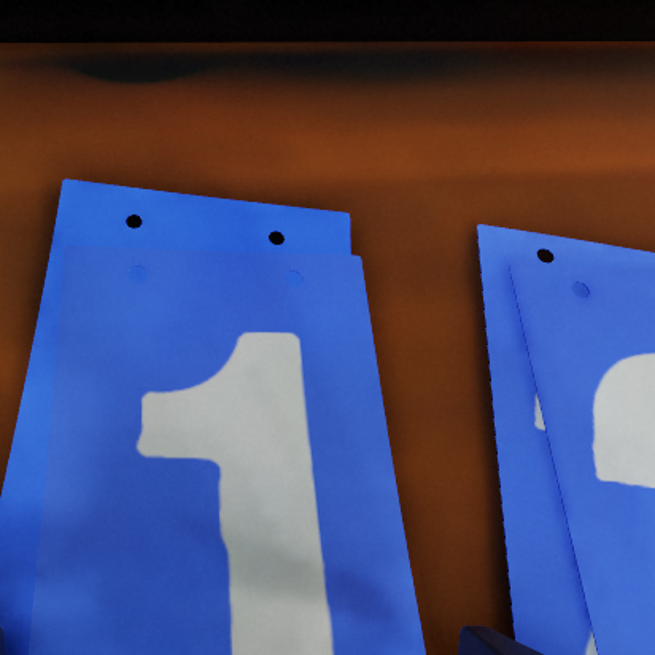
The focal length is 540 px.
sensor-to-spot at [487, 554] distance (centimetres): 13
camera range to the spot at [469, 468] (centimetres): 14
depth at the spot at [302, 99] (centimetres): 19
